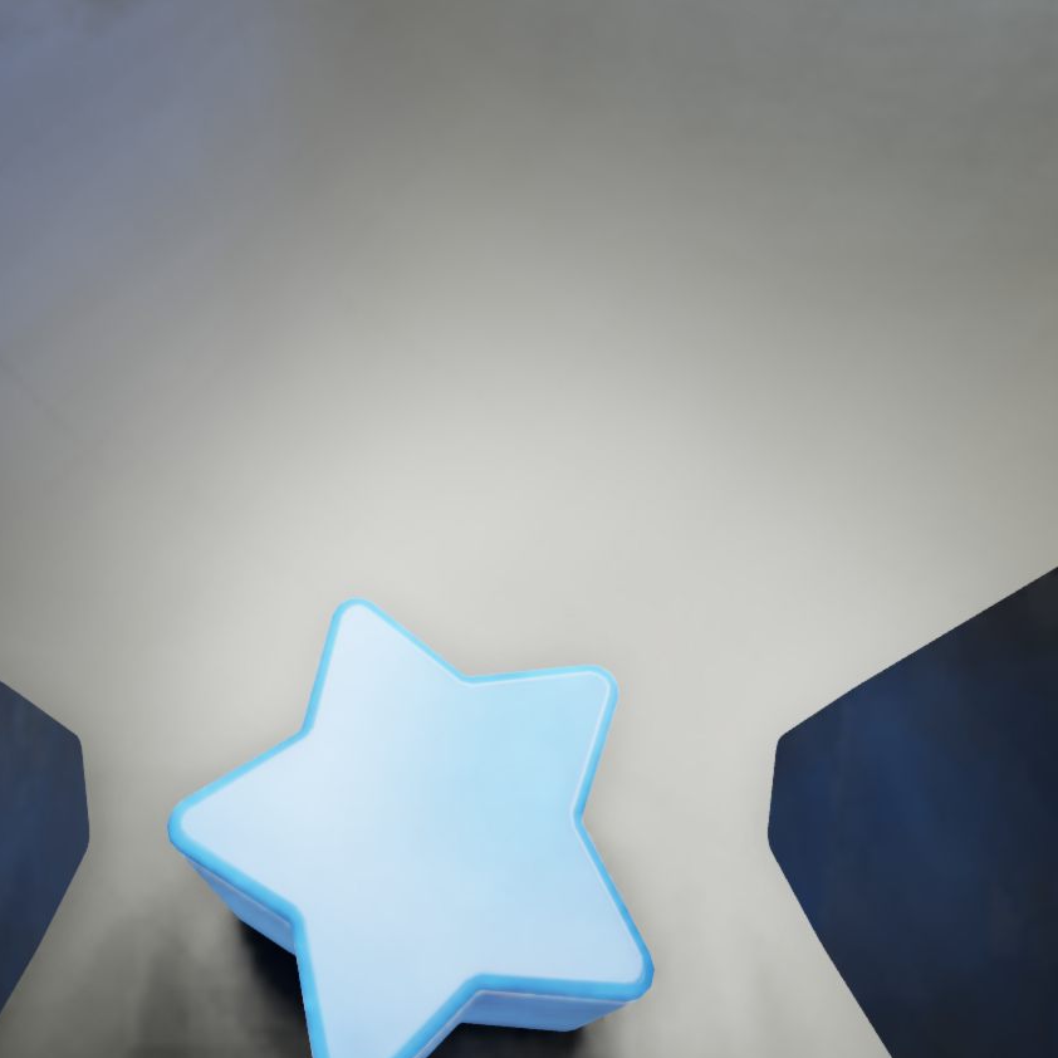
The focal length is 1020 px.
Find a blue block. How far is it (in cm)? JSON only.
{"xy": [449, 823], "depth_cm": 8.9}
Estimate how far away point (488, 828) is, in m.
0.089
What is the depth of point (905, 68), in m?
0.208
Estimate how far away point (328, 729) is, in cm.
9.3
